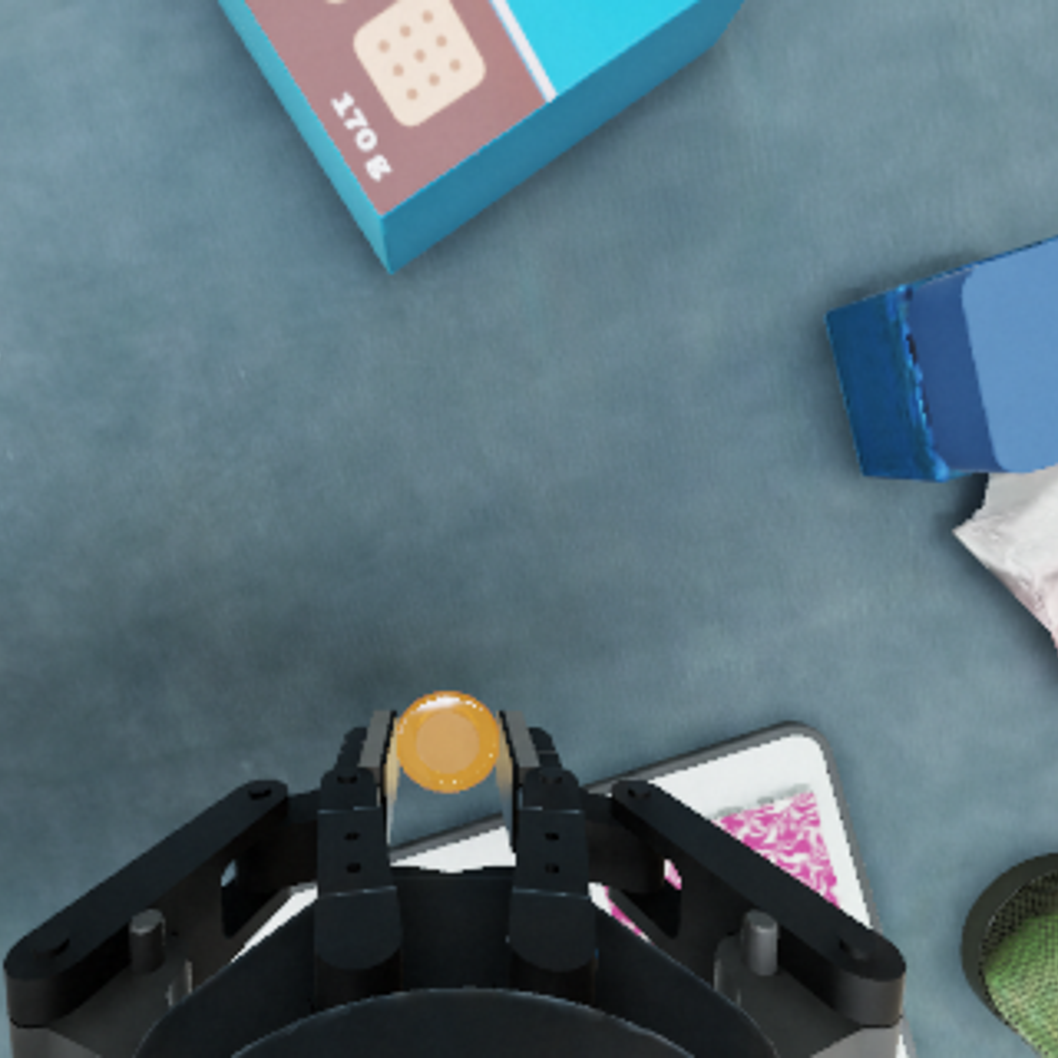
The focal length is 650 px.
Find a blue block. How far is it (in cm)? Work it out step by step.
Location: (1056, 362)
Endpoints: (991, 258), (1055, 466)
Apparent size = sqrt((1055 - 991)^2 + (466 - 258)^2) = 218 px
True size ≈ 6.0 cm
Depth = focal length * true size / apparent size = 650 * 6.0 / 218 = 17.9 cm
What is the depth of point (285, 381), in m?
0.238
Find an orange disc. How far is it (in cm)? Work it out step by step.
Location: (464, 745)
Endpoints: (397, 742), (498, 742)
Apparent size = 498 - 397 = 101 px
True size ≈ 2.9 cm
Depth = focal length * true size / apparent size = 650 * 2.9 / 101 = 18.7 cm
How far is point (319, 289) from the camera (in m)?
0.234
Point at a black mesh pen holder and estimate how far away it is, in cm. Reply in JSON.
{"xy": [1023, 877], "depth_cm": 25.6}
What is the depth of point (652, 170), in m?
0.229
